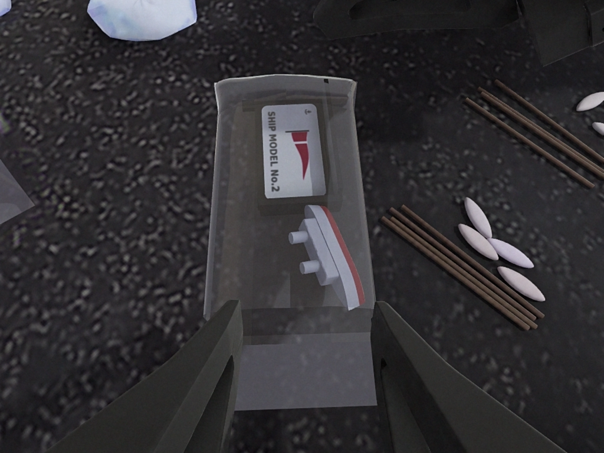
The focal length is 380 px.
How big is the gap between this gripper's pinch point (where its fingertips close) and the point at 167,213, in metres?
0.089

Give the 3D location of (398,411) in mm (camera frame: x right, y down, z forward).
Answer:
(23, 44, 90)

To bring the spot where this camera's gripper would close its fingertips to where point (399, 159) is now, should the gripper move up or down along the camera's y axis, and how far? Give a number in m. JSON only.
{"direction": "up", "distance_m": 0.058}

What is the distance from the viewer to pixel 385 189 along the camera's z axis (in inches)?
6.81

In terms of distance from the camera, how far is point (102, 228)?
162mm

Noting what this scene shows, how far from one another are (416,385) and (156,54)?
20.5 centimetres

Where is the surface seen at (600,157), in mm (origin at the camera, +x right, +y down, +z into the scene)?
(141, -33, 179)

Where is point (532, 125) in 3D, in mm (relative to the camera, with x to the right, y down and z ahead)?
(113, -50, 186)

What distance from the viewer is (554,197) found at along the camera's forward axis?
173 millimetres

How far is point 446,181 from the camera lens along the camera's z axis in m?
0.175

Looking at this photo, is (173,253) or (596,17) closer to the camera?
(596,17)

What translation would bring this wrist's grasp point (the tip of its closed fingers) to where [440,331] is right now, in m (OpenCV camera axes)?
(0.053, 0.015, 0.040)

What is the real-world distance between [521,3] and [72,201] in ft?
0.644

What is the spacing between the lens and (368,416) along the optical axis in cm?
13.6

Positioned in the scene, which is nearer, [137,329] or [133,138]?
[137,329]

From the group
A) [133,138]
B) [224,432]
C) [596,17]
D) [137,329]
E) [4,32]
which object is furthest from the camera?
[4,32]

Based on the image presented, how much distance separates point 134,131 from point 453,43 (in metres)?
0.176

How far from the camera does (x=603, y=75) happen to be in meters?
0.203

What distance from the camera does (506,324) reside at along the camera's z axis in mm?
150

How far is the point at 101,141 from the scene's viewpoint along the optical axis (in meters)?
0.180

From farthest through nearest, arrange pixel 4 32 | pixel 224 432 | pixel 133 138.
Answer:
pixel 4 32 > pixel 133 138 > pixel 224 432

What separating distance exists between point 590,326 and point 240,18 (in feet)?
0.743

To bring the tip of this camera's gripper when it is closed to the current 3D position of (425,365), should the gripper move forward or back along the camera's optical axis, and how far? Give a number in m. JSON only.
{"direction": "back", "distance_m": 0.037}

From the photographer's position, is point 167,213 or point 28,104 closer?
point 167,213

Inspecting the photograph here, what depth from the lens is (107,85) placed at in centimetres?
19.4

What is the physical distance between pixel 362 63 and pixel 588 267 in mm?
144

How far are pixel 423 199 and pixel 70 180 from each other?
0.160m
